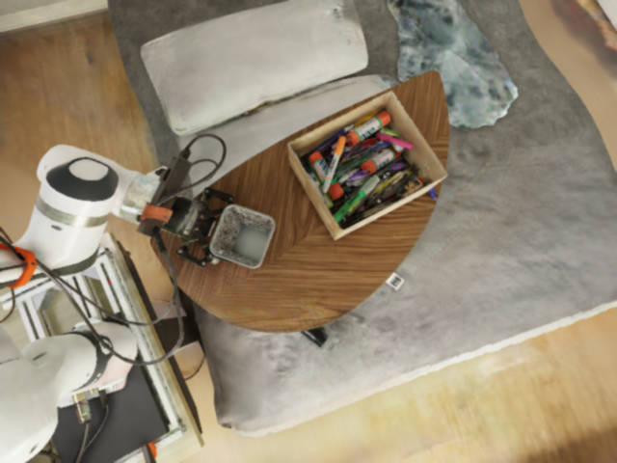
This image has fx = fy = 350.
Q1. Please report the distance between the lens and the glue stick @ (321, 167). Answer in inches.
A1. 27.1

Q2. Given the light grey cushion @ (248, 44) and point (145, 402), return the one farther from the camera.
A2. light grey cushion @ (248, 44)

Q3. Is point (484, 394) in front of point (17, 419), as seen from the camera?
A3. no

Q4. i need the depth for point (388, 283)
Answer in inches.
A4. 46.6

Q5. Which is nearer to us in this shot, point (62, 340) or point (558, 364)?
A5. point (62, 340)

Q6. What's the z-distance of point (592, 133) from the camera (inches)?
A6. 52.5

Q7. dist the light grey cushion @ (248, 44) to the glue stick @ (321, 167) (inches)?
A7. 24.0

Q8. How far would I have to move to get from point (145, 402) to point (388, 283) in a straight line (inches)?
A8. 31.0

